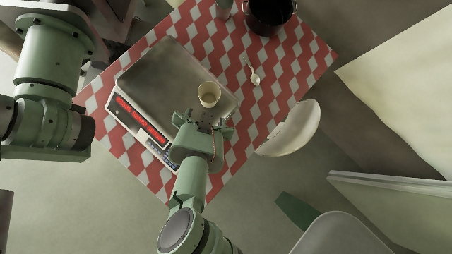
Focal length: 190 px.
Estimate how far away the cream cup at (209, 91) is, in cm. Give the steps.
Physical size ≈ 8.0 cm
Edge pixels: (209, 81), (209, 107)
Apparent size = 107 - 81 = 26 px
Depth = focal length × physical size / apparent size = 190 × 8.0 / 26 = 58.5 cm
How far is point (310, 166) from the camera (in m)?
1.523
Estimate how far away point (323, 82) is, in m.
1.132
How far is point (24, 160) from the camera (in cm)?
128.5
